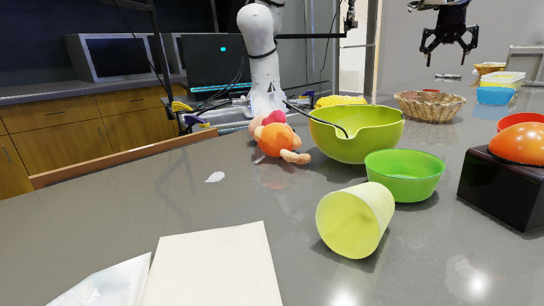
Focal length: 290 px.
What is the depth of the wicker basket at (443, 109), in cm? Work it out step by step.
True size ≈ 17.2 cm
Opposite edges: (397, 102), (459, 109)
Size in pixels = √((459 - 397)² + (109 - 102)²) = 62 px
Distance from the camera = focal length · true size / size in pixels = 290 · 17.2 / 62 = 80.5 cm
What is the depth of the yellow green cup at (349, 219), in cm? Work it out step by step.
True size ≈ 9.2 cm
Opposite edges: (334, 251), (368, 182)
Size in pixels = √((368 - 334)² + (251 - 182)²) = 77 px
Distance from the camera = focal length · true size / size in pixels = 290 · 9.2 / 77 = 34.6 cm
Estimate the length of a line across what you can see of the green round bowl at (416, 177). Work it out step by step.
True size ≈ 10.3 cm
Opposite edges: (367, 175), (441, 175)
Size in pixels = 441 - 367 = 74 px
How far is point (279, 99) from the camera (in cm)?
114.4
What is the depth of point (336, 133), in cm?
47.0
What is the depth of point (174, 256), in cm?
33.3
